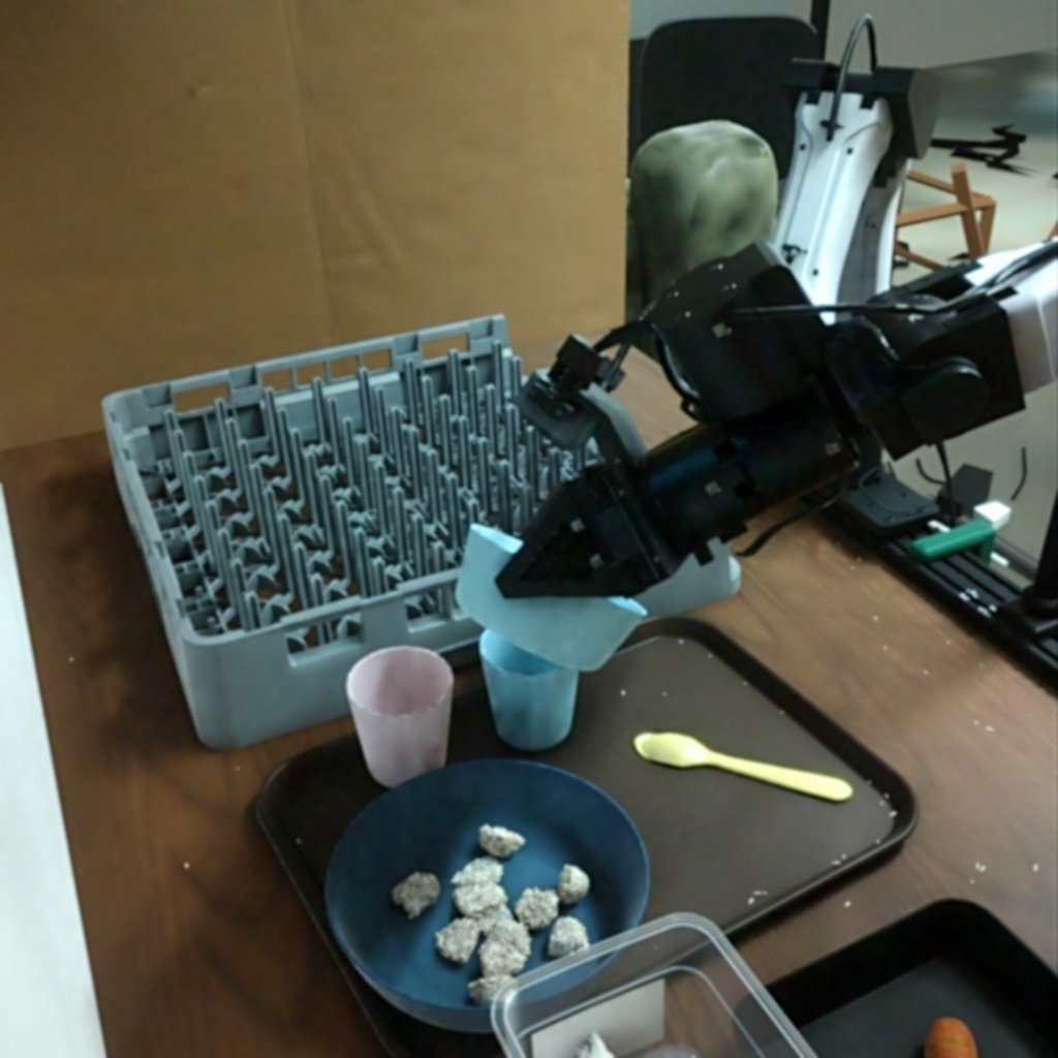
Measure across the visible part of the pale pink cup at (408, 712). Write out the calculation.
True span ≈ 6.9 cm
Edge pixels: (357, 727), (451, 700)
Span in the image = √((451 - 357)² + (727 - 700)²) = 98 px
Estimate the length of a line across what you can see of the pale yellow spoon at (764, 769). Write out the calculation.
True span ≈ 16.1 cm
Edge pixels: (635, 741), (850, 788)
Span in the image = √((850 - 635)² + (788 - 741)²) = 220 px
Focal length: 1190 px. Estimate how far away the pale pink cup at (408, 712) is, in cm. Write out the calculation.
Distance = focal length · true span / span in the image = 1190 · 6.9 / 98 = 83.8 cm
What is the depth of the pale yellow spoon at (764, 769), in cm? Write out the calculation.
Distance = focal length · true span / span in the image = 1190 · 16.1 / 220 = 87.1 cm
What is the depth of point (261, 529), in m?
1.16
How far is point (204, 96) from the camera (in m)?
1.28
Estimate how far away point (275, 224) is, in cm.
137.5
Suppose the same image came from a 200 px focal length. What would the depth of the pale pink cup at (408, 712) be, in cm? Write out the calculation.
Distance = focal length · true span / span in the image = 200 · 6.9 / 98 = 14.1 cm
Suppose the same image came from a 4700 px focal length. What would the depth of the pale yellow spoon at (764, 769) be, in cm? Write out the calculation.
Distance = focal length · true span / span in the image = 4700 · 16.1 / 220 = 344.0 cm
